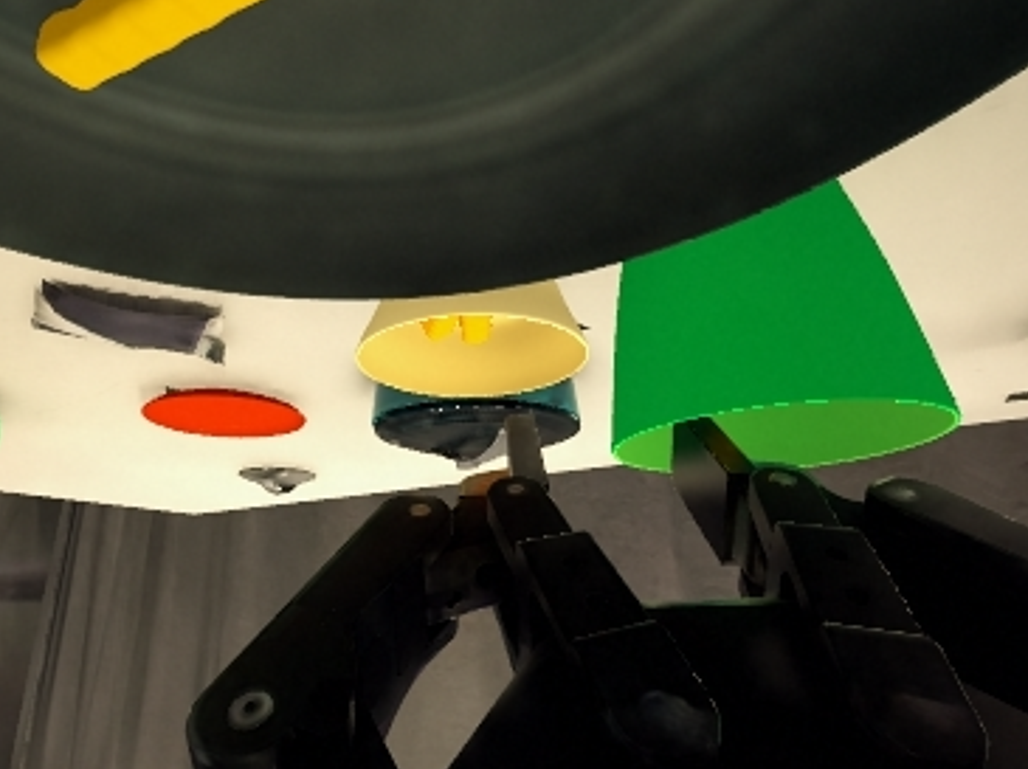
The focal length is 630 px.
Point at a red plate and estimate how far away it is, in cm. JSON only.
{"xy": [212, 407], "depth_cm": 38.9}
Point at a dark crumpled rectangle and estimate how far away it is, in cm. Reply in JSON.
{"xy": [133, 330], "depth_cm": 27.7}
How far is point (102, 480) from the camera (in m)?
0.652
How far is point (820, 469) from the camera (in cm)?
86.3
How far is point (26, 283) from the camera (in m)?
0.247
